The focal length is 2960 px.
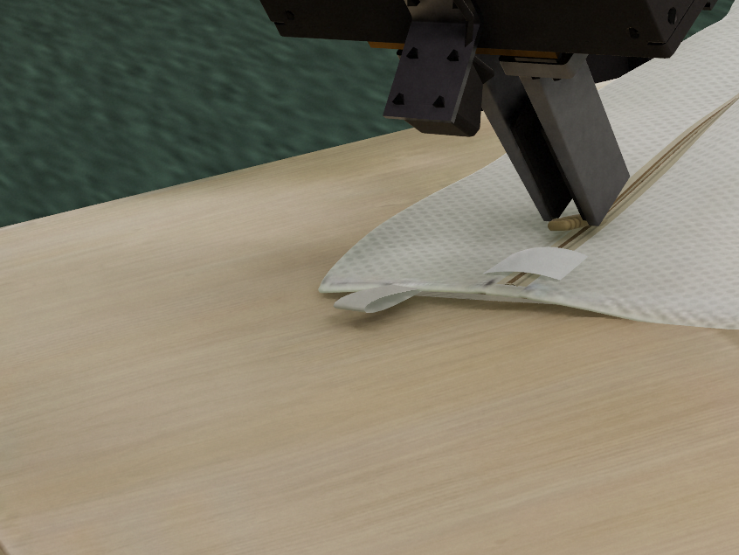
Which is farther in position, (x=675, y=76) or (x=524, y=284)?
(x=675, y=76)

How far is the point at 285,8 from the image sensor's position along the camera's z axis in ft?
3.24

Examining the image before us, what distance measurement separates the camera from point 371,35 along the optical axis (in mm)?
976

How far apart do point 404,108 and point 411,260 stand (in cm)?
8.8

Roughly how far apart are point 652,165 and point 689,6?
0.496 feet

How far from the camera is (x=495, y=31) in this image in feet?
3.09

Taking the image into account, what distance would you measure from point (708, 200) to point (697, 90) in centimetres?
12.0

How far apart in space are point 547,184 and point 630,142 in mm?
85

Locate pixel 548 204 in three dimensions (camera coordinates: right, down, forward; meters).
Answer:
(0.061, -0.025, 1.014)

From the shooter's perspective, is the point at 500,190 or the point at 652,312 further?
the point at 500,190

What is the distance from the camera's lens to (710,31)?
1.19 m

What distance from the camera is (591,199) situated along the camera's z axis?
39.41 inches

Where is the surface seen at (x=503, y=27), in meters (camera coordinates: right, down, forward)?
(0.043, -0.079, 0.938)

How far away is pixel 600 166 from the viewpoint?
1003 mm

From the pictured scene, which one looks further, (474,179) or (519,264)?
(474,179)

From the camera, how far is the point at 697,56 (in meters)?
1.16

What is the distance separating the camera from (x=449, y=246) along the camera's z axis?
3.358 ft

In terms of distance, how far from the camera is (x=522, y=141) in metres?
1.00

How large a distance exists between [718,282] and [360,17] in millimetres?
146

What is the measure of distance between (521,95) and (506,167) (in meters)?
0.10

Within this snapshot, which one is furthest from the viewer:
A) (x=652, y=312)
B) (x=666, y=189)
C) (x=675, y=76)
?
(x=675, y=76)

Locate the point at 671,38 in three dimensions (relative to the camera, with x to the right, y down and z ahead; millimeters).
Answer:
(93, -73, 907)

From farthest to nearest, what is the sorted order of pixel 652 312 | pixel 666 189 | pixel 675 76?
pixel 675 76 → pixel 666 189 → pixel 652 312
